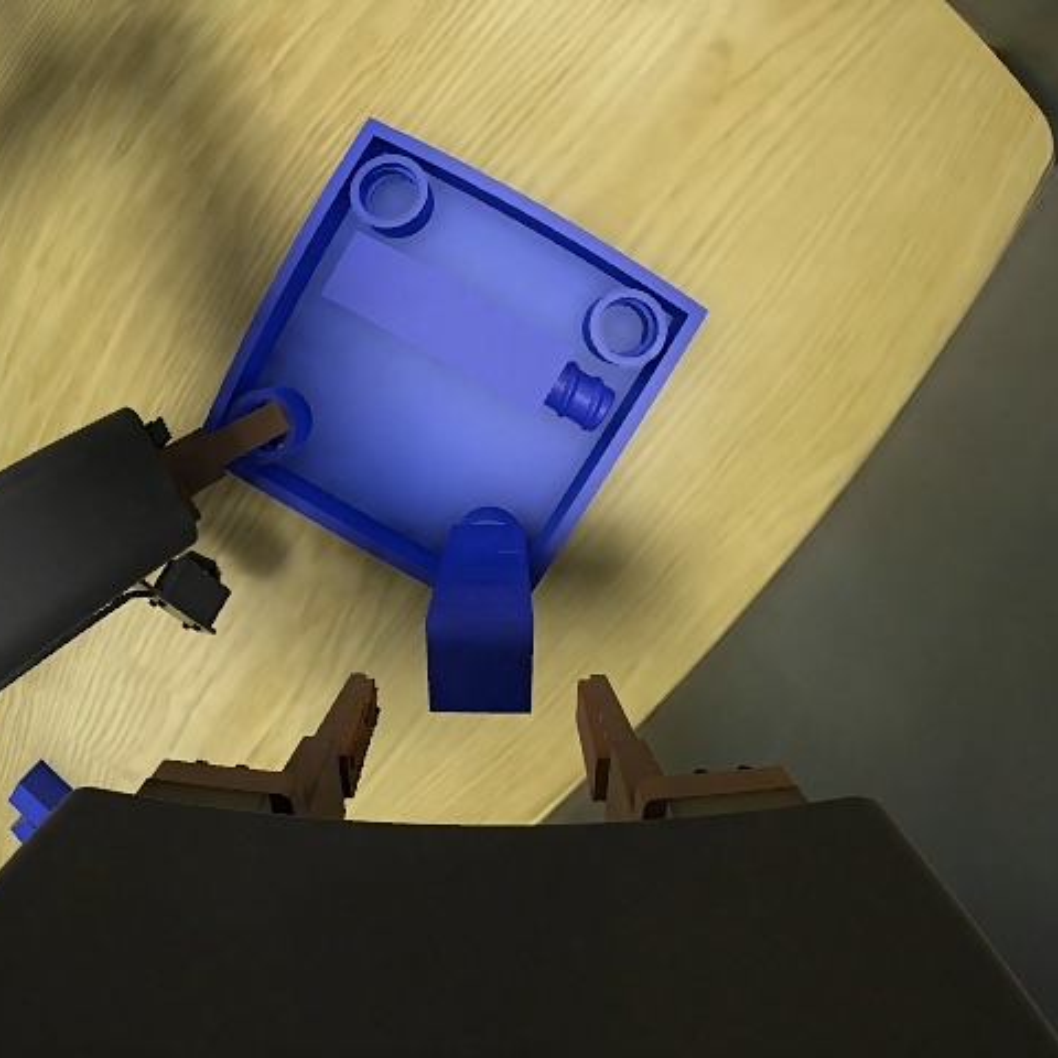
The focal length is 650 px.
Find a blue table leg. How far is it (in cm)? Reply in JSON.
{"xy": [463, 677], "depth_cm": 17.7}
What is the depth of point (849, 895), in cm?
6.4
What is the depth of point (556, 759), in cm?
33.4
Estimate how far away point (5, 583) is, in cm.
12.6
